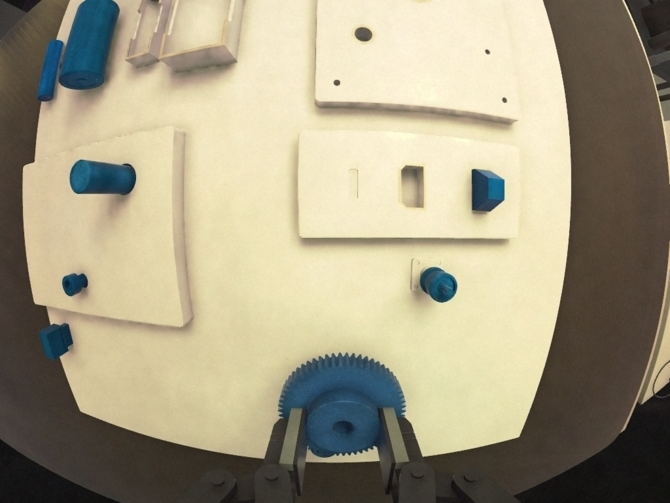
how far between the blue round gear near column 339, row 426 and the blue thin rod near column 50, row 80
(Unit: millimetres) About 298 millimeters.
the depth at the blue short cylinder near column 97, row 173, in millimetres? About 99 millimeters.
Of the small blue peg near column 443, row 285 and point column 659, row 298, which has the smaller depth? The small blue peg near column 443, row 285.
